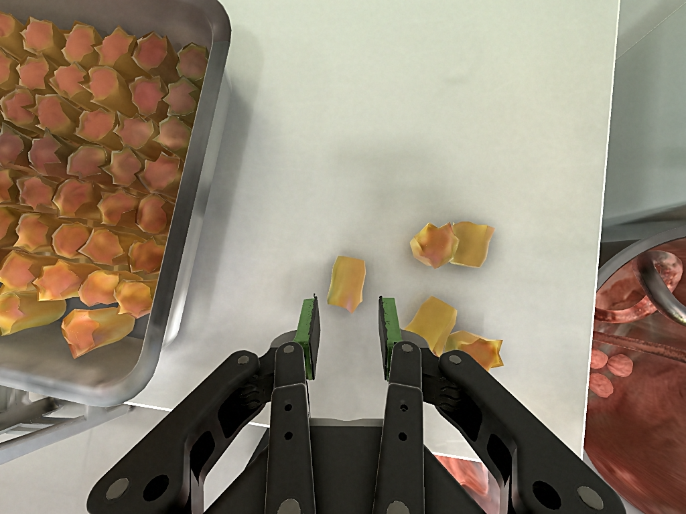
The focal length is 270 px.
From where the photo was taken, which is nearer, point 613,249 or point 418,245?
point 418,245

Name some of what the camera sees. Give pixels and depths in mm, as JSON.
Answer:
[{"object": "spiral hook", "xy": [653, 299], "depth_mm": 432}, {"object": "dumpling", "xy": [350, 270], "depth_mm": 201}, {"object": "mixer bowl", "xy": [624, 253], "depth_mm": 393}]

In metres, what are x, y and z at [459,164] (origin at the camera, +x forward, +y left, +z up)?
(0.229, -0.098, 0.078)

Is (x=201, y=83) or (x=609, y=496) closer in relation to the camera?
(x=609, y=496)

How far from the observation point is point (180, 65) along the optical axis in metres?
0.207

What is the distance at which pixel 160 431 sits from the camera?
8.6 cm

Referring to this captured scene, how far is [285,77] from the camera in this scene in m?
0.239

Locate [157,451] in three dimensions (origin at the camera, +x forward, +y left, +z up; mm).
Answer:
(80, 55, -58)

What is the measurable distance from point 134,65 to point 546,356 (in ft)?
1.331

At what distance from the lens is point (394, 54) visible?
23.7cm

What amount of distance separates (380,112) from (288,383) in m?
0.224

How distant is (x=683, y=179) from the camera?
0.342 metres

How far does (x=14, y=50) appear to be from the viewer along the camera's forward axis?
221mm

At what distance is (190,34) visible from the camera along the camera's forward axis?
210 mm

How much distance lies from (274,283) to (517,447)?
0.617ft

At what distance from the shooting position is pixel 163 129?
202 mm

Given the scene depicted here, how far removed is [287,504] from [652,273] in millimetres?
648

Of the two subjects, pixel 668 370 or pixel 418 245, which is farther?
pixel 668 370
